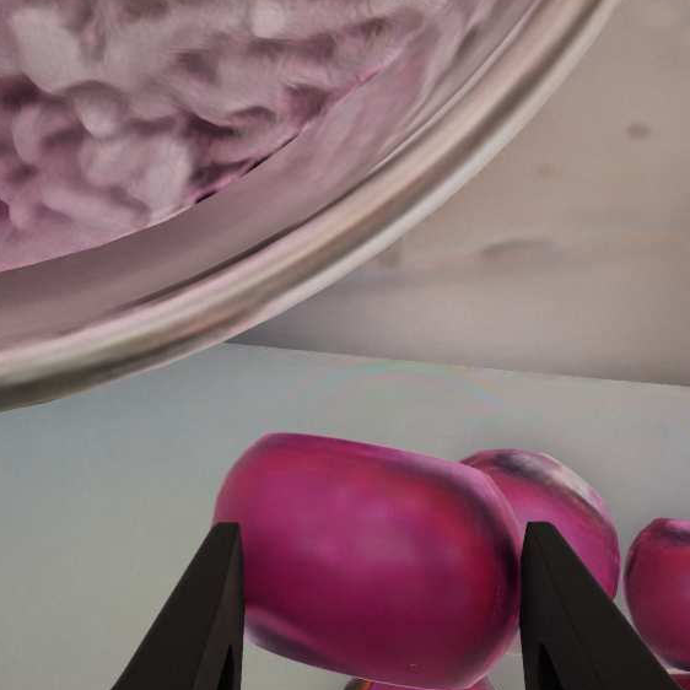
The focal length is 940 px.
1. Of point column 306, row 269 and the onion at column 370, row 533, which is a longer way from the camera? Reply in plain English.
The farther one is point column 306, row 269.
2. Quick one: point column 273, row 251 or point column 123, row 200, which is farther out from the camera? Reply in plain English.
It's point column 123, row 200.
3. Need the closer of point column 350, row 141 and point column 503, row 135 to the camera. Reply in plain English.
point column 503, row 135
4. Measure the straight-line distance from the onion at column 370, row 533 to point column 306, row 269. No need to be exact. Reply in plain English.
Just about 0.05 metres.
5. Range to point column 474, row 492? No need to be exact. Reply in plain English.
0.12 metres from the camera.
